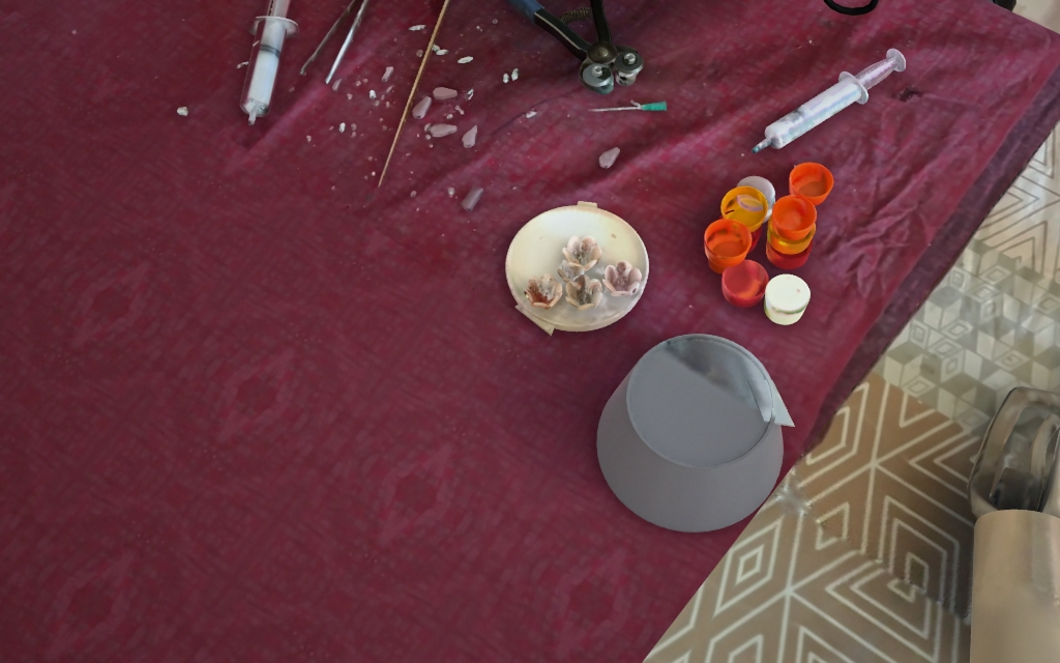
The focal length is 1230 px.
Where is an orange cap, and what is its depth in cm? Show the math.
Location: (803, 214)
Edges: (794, 194), (794, 240)
Span in the image = 240 − 194 = 46 px
Actual span ≈ 3.0 cm
Depth = focal length × actual span ÷ span in the image = 1230 × 3.0 ÷ 46 = 80.2 cm
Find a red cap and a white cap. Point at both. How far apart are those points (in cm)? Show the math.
Red cap: pixel (748, 285), depth ≈ 81.8 cm
White cap: pixel (784, 298), depth ≈ 79.0 cm
Difference across the image ≈ 2.0 cm
Depth difference = 81.8 − 79.0 = 2.8 cm
Total distance = √(difference across the image² + depth difference²) = √(2.0² + 2.8²) = 3.4 cm
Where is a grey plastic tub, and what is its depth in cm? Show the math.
Location: (668, 433)
Edges: (636, 514), (757, 358)
Span in the image = √((757 − 636)² + (514 − 358)²) = 197 px
Actual span ≈ 12.0 cm
Depth = focal length × actual span ÷ span in the image = 1230 × 12.0 ÷ 197 = 74.9 cm
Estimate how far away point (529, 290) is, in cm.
81.1
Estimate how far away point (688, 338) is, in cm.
75.6
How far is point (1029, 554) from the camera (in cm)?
68.5
